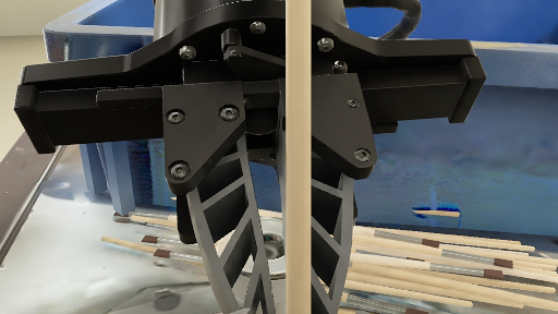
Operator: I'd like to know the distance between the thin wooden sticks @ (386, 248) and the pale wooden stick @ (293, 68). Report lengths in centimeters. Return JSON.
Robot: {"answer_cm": 27}
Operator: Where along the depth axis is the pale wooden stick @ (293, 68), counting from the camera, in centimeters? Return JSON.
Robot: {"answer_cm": 9}
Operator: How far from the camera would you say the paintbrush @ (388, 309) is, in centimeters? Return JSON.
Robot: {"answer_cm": 30}
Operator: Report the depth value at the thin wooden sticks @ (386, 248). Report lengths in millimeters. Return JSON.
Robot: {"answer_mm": 341}
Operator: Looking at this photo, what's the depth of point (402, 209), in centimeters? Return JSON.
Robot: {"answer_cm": 37}
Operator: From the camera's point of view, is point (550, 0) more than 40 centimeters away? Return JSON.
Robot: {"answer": true}
